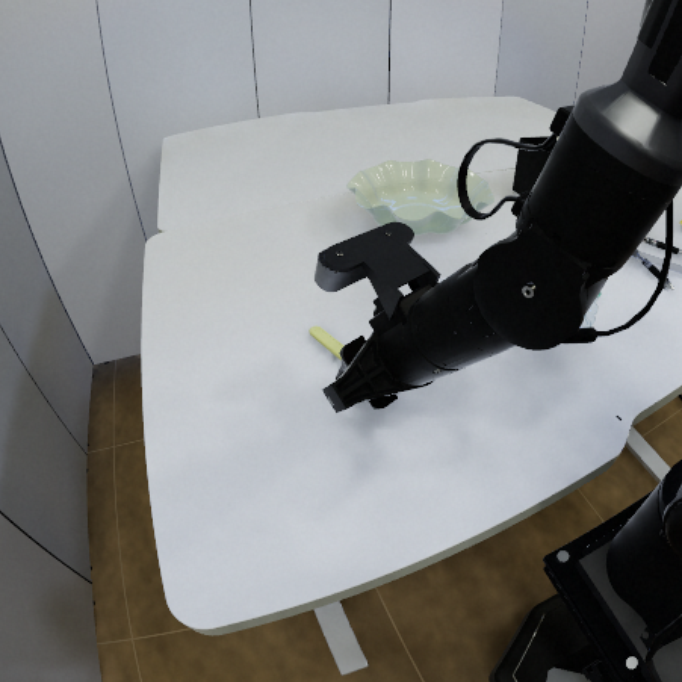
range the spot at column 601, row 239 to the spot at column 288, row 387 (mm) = 330
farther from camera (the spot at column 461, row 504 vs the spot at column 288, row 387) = spot at column 288, row 387
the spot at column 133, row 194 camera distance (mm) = 1184
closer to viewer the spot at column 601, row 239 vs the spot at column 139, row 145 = spot at column 601, row 239
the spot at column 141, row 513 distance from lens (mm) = 1109
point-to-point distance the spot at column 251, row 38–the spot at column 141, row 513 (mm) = 1311
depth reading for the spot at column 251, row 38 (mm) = 1015
